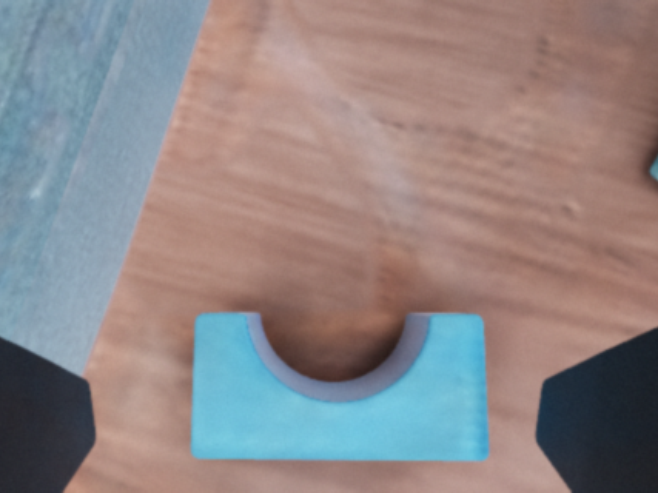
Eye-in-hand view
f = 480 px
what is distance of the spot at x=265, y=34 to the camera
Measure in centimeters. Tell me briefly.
Approximately 14.2 cm.
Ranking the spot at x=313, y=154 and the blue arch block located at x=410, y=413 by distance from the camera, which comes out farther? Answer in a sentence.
The more distant is the spot at x=313, y=154.
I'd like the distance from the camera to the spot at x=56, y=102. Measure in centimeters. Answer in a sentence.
The camera is 20.9 cm from the spot at x=56, y=102.
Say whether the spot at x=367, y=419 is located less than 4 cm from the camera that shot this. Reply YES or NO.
NO
